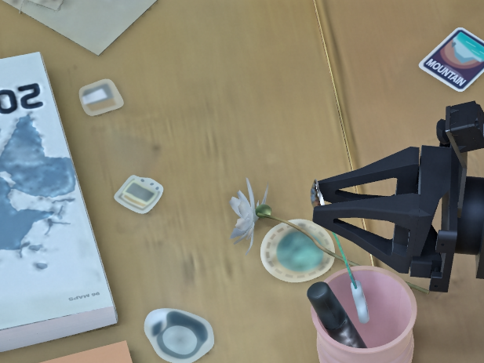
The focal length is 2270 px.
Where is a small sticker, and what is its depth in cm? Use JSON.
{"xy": [94, 94], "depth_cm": 196.8}
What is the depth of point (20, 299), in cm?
180.1
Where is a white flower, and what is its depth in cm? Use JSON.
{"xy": [264, 212], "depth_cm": 187.5}
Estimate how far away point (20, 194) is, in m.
1.86
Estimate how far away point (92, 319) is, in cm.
180.8
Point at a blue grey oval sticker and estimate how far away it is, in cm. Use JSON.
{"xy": [179, 330], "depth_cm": 182.4}
